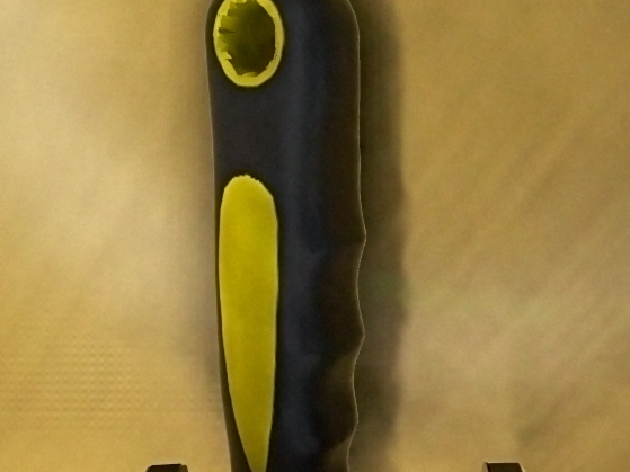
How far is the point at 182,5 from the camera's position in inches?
4.52

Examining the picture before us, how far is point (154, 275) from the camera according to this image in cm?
13.2

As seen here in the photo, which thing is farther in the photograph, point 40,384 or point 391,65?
point 40,384

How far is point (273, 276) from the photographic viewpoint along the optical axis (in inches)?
4.10

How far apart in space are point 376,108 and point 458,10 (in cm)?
2.2

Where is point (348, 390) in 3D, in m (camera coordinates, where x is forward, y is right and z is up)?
(0.117, 0.006, -0.028)

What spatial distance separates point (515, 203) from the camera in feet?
0.405

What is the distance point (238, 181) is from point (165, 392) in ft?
0.192

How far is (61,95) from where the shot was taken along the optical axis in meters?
0.121

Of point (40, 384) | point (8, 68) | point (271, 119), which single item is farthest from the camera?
point (40, 384)

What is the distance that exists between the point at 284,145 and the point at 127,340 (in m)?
0.062

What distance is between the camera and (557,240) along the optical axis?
126 mm

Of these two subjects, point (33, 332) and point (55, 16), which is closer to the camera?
point (55, 16)

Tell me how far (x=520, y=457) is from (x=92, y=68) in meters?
0.119

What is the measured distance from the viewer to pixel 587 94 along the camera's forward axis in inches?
4.57

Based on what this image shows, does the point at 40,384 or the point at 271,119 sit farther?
the point at 40,384

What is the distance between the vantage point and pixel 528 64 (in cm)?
11.5

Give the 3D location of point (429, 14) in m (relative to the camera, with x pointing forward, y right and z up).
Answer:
(0.113, 0.020, 0.039)

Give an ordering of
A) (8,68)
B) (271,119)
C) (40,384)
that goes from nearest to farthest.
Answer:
(271,119), (8,68), (40,384)

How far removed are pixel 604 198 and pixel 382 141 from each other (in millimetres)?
44

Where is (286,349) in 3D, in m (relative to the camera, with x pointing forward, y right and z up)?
(0.106, -0.005, -0.018)

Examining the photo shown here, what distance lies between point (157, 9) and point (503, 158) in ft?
0.221

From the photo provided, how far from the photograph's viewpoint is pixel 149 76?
119 mm
